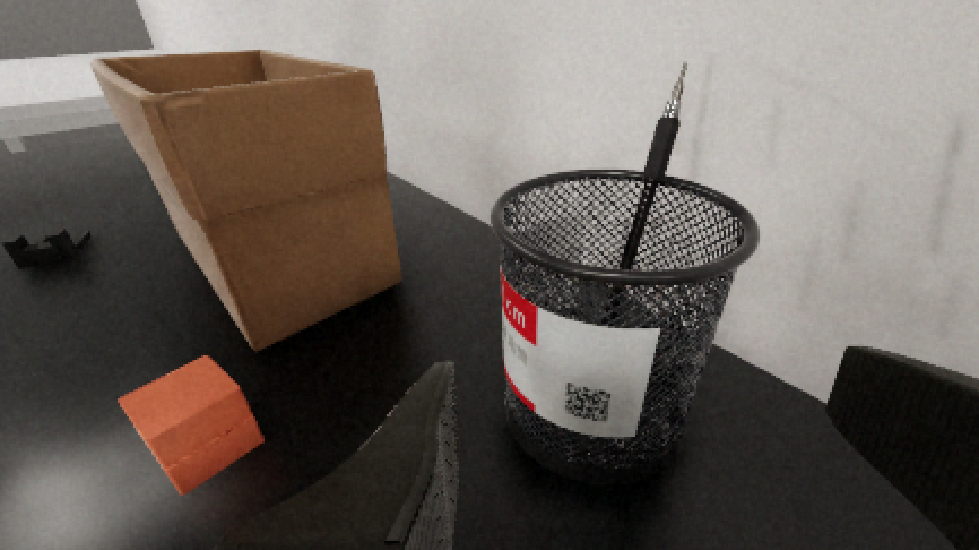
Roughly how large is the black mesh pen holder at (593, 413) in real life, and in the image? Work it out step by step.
Actual size ≈ 12.8 cm
Edges: (625, 169), (625, 484)
Size in the image = 484 − 169 = 315 px
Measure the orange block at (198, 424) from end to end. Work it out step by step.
Actual size ≈ 4.5 cm
Edges: (166, 376), (226, 466)
Size in the image = √((226 − 166)² + (466 − 376)²) = 108 px
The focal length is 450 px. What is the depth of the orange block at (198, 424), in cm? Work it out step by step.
Depth = focal length × actual size / size in the image = 450 × 4.5 / 108 = 18.8 cm
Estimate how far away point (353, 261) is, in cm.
27.1
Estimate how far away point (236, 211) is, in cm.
21.3
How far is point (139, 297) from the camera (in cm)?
30.5
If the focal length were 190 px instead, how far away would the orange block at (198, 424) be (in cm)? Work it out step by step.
Depth = focal length × actual size / size in the image = 190 × 4.5 / 108 = 7.9 cm
